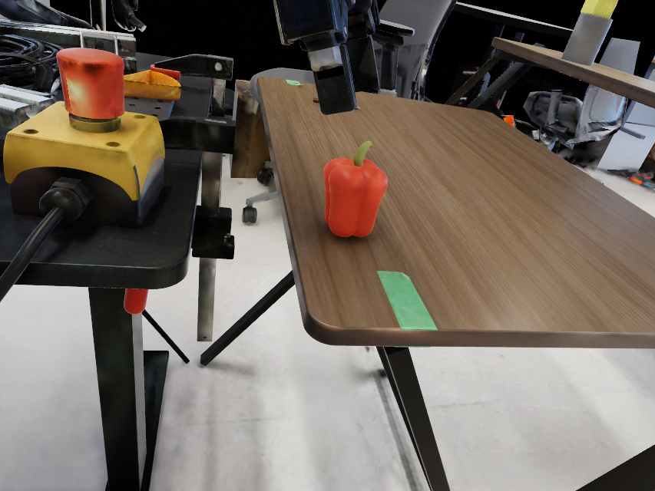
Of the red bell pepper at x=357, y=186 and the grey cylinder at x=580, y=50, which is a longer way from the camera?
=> the grey cylinder
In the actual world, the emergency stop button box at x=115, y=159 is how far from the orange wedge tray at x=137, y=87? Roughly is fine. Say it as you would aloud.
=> ten inches
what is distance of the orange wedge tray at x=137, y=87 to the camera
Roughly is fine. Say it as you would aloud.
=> twenty inches
